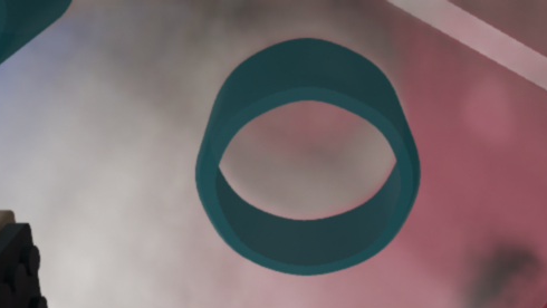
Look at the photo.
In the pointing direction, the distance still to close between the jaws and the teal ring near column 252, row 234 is 4.2 cm.
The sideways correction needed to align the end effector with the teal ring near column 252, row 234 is 0.8 cm left.
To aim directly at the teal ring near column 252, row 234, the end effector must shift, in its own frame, down.
